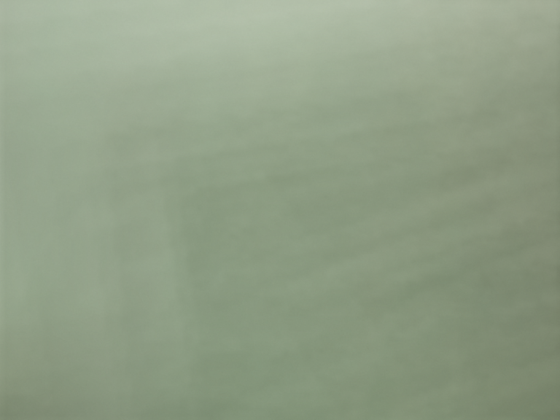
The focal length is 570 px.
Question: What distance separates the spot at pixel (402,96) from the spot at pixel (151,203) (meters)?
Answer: Estimated: 0.055 m.

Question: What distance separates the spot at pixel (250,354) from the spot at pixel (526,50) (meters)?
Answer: Estimated: 0.083 m.

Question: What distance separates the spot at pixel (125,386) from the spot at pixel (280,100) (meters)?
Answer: Estimated: 0.062 m.

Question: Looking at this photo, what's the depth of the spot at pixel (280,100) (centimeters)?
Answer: It's about 11.6 cm away.

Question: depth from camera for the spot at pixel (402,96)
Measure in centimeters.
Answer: 11.6 cm.

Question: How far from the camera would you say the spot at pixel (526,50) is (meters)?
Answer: About 0.118 m from the camera.

